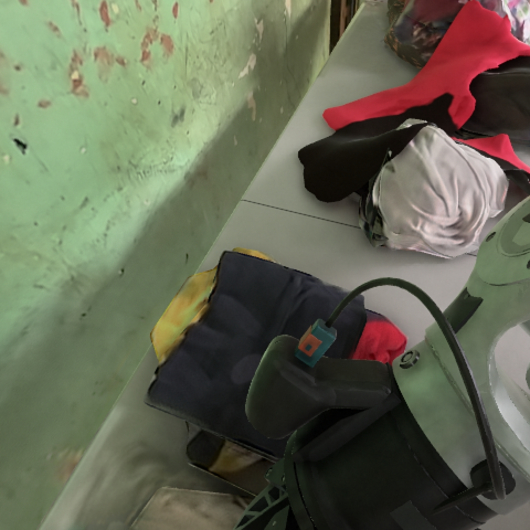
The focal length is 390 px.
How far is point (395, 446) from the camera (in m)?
0.16
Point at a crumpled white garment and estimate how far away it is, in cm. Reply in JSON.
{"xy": [420, 214], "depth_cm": 39.3}
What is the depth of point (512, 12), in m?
0.56
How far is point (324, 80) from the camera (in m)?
0.66
